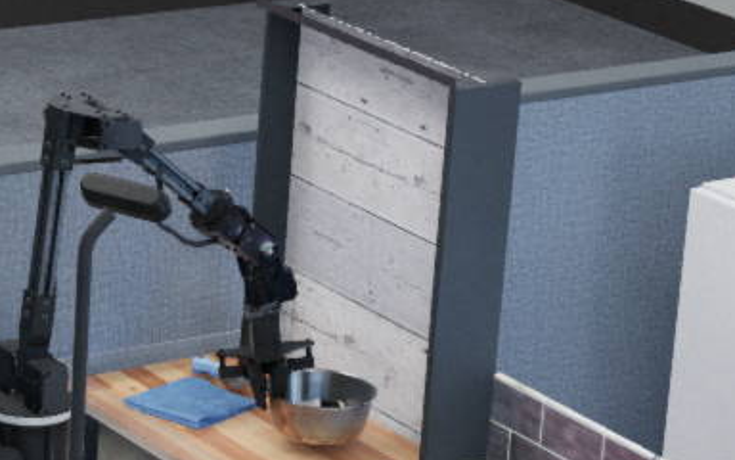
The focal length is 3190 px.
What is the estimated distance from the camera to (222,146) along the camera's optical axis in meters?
3.659

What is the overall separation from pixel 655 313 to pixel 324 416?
3.043 ft

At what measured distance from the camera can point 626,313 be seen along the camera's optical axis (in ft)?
13.545

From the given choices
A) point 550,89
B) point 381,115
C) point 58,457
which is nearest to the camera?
point 58,457

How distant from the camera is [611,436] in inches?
127.02

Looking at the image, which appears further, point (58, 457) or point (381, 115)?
point (381, 115)

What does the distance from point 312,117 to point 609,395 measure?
2.675 feet

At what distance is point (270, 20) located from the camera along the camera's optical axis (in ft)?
11.406

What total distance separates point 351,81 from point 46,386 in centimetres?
51.9

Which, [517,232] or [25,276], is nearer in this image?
[25,276]

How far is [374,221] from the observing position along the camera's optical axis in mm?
3445

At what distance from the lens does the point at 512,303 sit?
4.002 meters

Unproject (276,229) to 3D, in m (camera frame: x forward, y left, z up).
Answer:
(3.573, 0.102, 0.001)

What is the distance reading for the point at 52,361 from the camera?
3.182 m

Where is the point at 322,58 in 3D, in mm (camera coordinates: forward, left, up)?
(3484, 49, 187)

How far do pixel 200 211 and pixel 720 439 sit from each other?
0.916 m

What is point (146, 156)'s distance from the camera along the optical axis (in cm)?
320.6
